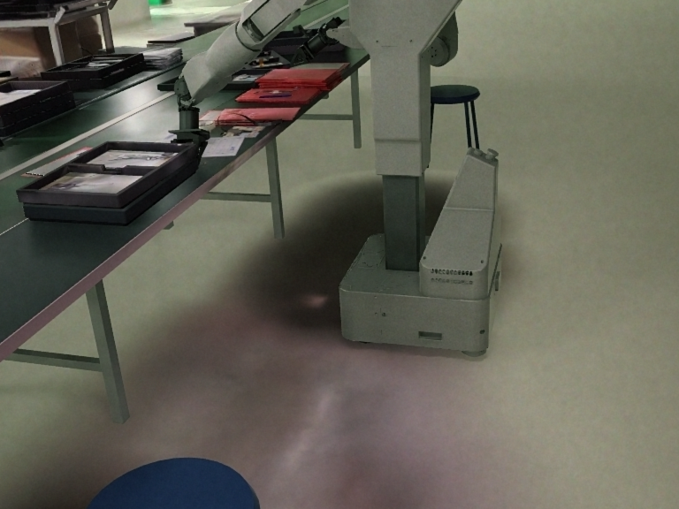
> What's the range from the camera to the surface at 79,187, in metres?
1.97
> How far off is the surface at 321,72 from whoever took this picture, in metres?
3.25
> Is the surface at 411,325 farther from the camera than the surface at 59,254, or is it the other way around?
surface at 411,325
